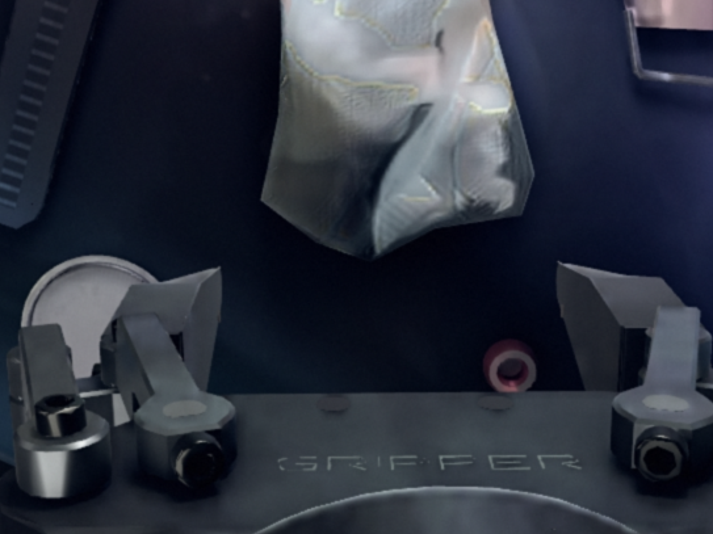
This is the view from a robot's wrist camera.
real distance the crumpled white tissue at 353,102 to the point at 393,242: 41 mm
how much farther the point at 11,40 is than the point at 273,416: 147 mm
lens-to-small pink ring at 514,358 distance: 317 mm
